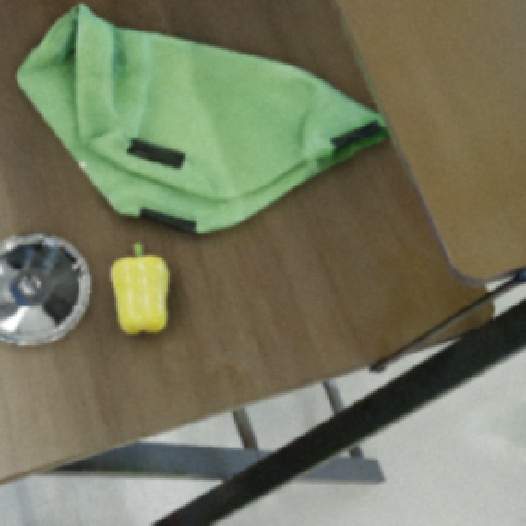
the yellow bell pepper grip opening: 1.6 in
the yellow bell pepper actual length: 2.8 in
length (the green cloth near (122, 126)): 10.6 in
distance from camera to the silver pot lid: 40.5 in
